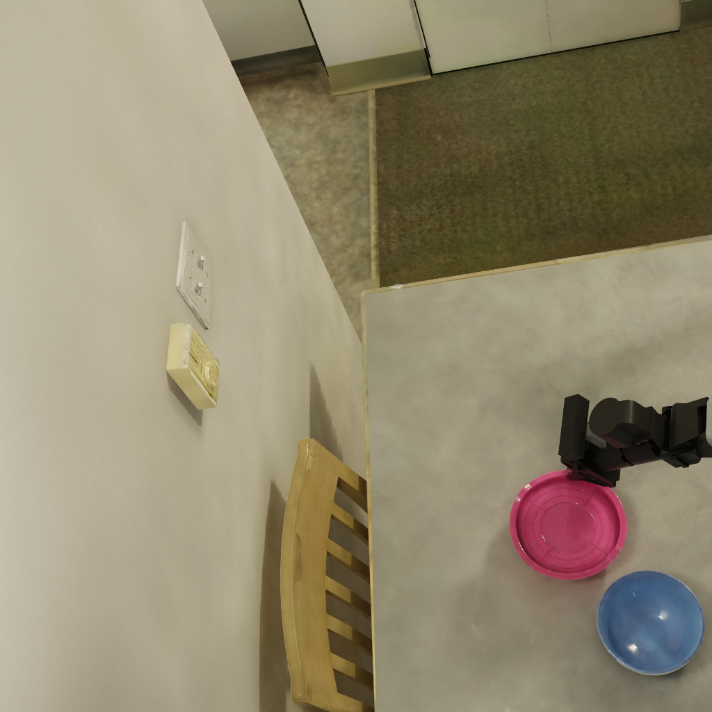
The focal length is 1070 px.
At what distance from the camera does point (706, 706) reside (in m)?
1.51

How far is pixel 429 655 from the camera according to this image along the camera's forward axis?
1635 millimetres

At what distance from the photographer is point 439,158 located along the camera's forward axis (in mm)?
3113

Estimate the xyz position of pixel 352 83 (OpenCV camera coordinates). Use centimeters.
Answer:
(-1.0, -84.3, 330.9)

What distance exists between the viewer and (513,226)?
2928mm

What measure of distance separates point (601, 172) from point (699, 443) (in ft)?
5.45

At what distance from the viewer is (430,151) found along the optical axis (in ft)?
10.28

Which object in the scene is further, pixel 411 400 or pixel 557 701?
pixel 411 400

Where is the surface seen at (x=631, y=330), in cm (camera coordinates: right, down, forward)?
(47.2, -4.3, 182.9)

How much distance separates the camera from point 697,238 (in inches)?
74.39

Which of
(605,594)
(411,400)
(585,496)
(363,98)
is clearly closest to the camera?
(605,594)

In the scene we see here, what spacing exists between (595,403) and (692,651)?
0.44 meters

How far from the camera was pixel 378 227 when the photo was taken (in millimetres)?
3038

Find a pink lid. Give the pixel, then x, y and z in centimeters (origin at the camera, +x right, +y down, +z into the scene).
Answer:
[553,533], at (30.4, 27.3, 164.1)

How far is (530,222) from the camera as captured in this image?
2.92 metres

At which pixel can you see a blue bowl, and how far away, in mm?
(631, 619), 1582 mm

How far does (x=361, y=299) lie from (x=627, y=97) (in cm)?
145.3

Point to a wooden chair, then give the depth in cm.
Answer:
(300, 511), 166.2 cm

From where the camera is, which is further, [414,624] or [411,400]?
[411,400]

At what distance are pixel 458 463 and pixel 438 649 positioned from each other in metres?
0.31
